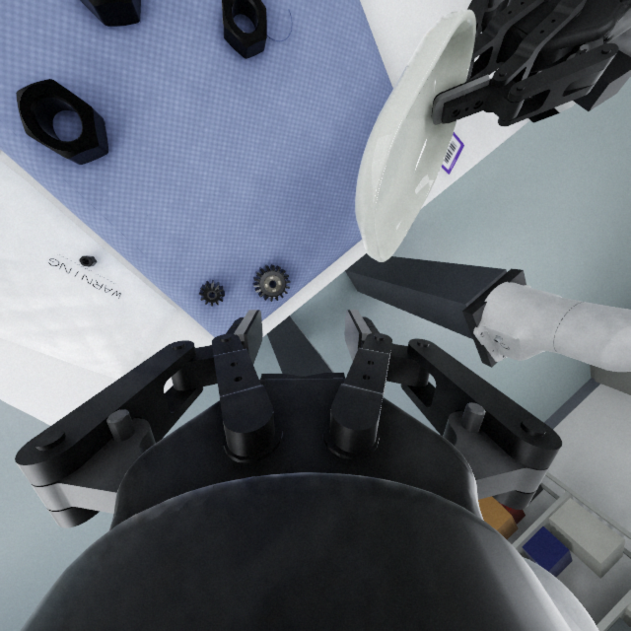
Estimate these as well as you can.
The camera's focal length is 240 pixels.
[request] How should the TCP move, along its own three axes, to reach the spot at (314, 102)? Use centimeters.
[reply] Right by 1.6cm, up by 20.3cm, forward by 24.8cm.
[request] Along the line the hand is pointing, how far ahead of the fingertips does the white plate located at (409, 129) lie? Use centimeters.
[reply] Approximately 9.4cm.
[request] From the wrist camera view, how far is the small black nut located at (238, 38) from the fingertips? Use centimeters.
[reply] Approximately 32.0cm.
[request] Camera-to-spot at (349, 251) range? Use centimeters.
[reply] Approximately 41.5cm.
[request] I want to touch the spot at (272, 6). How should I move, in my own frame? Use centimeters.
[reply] Left by 3.1cm, up by 28.5cm, forward by 24.1cm.
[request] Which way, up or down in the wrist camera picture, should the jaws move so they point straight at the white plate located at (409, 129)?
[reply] Up.
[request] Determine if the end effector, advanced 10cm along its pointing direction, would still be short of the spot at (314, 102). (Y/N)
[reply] Y.
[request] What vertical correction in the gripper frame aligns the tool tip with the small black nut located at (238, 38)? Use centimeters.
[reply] Up by 23.8cm.
